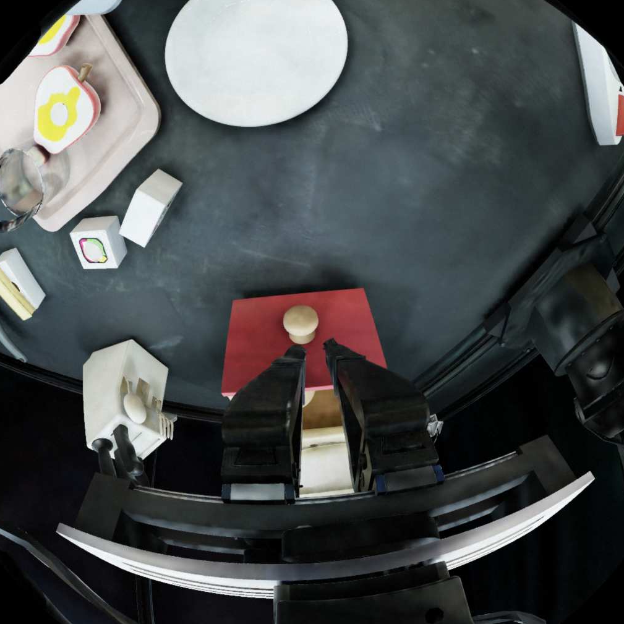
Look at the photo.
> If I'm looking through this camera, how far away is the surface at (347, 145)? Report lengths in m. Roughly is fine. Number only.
0.15
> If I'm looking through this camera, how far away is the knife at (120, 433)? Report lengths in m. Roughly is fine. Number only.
0.20
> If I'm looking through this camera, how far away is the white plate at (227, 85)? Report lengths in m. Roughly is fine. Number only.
0.11
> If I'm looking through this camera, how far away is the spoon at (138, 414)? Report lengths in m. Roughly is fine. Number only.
0.22
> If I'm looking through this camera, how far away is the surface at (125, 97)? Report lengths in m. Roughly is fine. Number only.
0.10
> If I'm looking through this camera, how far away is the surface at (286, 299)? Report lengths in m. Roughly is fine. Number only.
0.23
